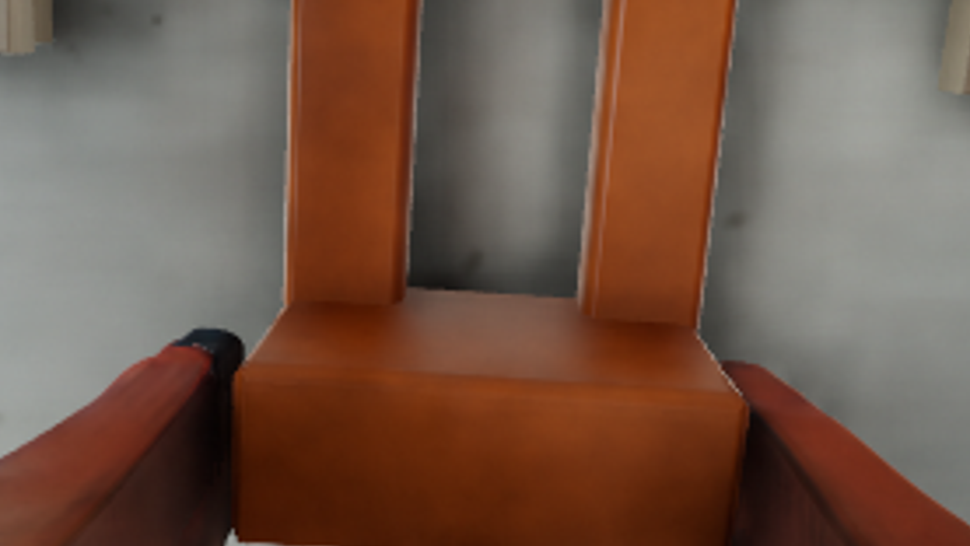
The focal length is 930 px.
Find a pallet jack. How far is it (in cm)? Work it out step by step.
Pixel: (544, 407)
Edges: (234, 393), (745, 401)
Size in pixels = √((745 − 234)² + (401 − 393)²) = 511 px
Actual size ≈ 5.4 cm
Distance from the camera = focal length × actual size / size in pixels = 930 × 5.4 / 511 = 9.8 cm
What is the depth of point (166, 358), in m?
0.104
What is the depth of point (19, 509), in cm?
7.5
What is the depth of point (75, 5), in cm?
13.1
